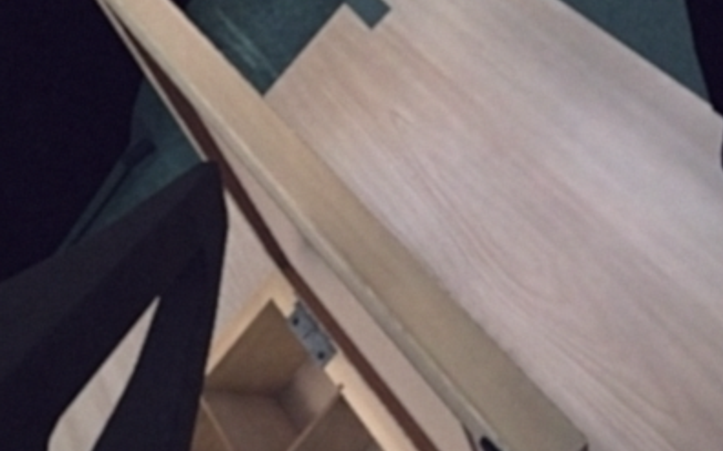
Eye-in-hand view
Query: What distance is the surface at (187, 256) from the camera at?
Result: 11.4 cm
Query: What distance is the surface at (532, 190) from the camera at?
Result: 44.4 cm
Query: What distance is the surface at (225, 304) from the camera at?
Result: 55.1 cm
